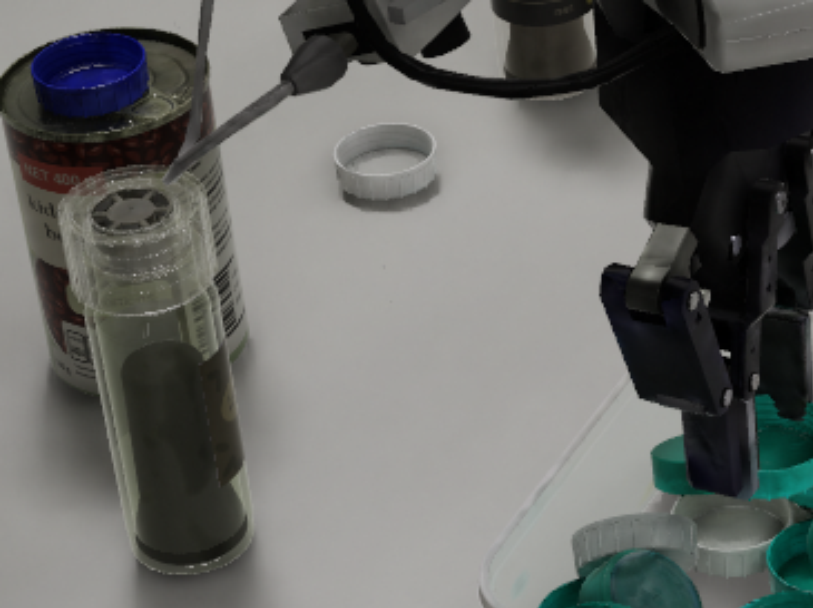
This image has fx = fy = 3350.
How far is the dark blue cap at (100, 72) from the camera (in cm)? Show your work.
Real size ≈ 3.9 cm
Opposite edges: (33, 82), (146, 66)
Apparent size = √((146 - 33)² + (82 - 66)²) = 114 px
Depth = focal length × real size / apparent size = 3350 × 3.9 / 114 = 114.6 cm
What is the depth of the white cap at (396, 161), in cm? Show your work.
Real size ≈ 4.1 cm
Opposite edges: (334, 161), (436, 161)
Apparent size = 436 - 334 = 102 px
Depth = focal length × real size / apparent size = 3350 × 4.1 / 102 = 134.7 cm
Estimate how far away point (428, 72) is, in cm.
88.3
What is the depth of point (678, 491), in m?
1.097
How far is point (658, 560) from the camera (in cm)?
104.2
